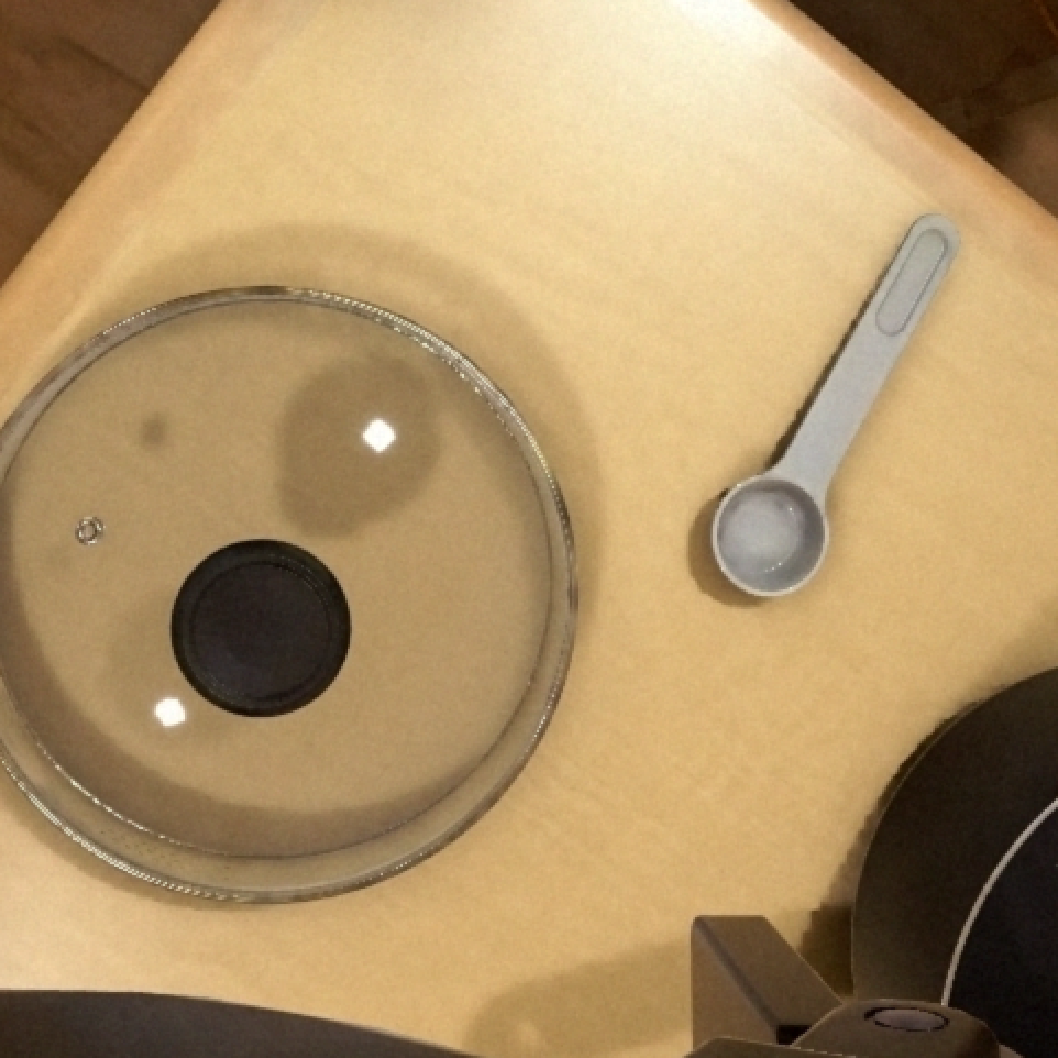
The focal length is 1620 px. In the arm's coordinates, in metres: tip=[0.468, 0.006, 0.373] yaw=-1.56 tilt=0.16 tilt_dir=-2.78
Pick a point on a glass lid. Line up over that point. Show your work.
Glass lid: pixel (254, 605)
Spot straight below the gripper: (316, 504)
Error right in the picture ≈ -0.019 m
Error up in the picture ≈ -0.026 m
Picture right, in the arm's axes = (cos(yaw), sin(yaw)) = (cos(-1.56), sin(-1.56)) = (0.011, -1.000)
Picture up, in the arm's axes = (-sin(yaw), cos(yaw)) = (1.000, 0.011)
Move = error right × picture right + error up × picture up = -0.019 × (0.011, -1.000) + (-0.026) × (1.000, 0.011) = (-0.026, 0.019) m
Target = tip + move = (0.468, 0.006) + (-0.026, 0.019) = (0.442, 0.025) m
Distance to move = √((-0.026)² + 0.019²) = 0.032 m
Lined up before moving (within 0.02 m)? 0.032 ≥ 0.02, so no
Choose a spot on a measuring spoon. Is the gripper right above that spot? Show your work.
Measuring spoon: pixel (746, 535)
Spot straight below the gripper: (316, 504)
Error right in the picture ≈ 0.151 m
Error up in the picture ≈ -0.018 m
Picture right, in the arm's axes = (cos(yaw), sin(yaw)) = (cos(-1.56), sin(-1.56)) = (0.011, -1.000)
Picture up, in the arm's axes = (-sin(yaw), cos(yaw)) = (1.000, 0.011)
Move = error right × picture right + error up × picture up = 0.151 × (0.011, -1.000) + (-0.018) × (1.000, 0.011) = (-0.016, -0.151) m
Target = tip + move = (0.468, 0.006) + (-0.016, -0.151) = (0.452, -0.145) m
Distance to move = √((-0.016)² + (-0.151)²) = 0.152 m
Lined up (within 0.02 m)? 0.152 ≥ 0.02, so no
